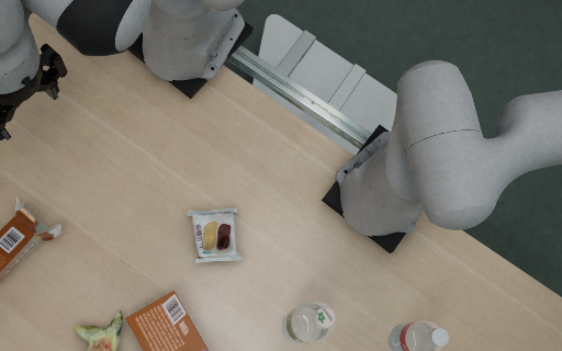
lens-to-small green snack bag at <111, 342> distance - 1.067 m
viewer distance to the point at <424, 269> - 1.225 m
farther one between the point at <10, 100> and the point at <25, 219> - The point at <25, 219>
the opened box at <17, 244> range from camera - 1.058 m
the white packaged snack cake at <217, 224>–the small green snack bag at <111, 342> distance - 0.276 m
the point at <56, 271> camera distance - 1.106 m
